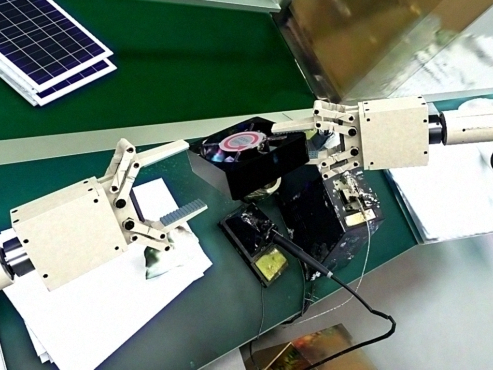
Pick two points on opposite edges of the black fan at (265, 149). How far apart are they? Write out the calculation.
True span: about 14.7 cm
Edge pixels: (200, 177), (305, 133)
Span in the image = sqrt((305 - 200)^2 + (177 - 133)^2) = 114 px
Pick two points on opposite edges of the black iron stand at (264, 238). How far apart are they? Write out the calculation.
True span: about 9.3 cm
Edge pixels: (240, 256), (278, 228)
Span in the image = sqrt((278 - 240)^2 + (256 - 228)^2) = 47 px
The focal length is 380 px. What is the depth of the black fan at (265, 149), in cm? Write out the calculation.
Depth = focal length * true span / span in the image = 380 * 14.7 / 114 = 49.0 cm
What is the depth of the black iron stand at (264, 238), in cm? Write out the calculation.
Depth = focal length * true span / span in the image = 380 * 9.3 / 47 = 75.2 cm
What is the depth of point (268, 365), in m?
1.152
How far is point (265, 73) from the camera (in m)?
1.108
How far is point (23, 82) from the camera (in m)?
0.690
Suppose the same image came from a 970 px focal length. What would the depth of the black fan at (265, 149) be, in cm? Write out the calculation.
Depth = focal length * true span / span in the image = 970 * 14.7 / 114 = 125.1 cm
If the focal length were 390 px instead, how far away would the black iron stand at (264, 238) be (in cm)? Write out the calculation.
Depth = focal length * true span / span in the image = 390 * 9.3 / 47 = 77.2 cm
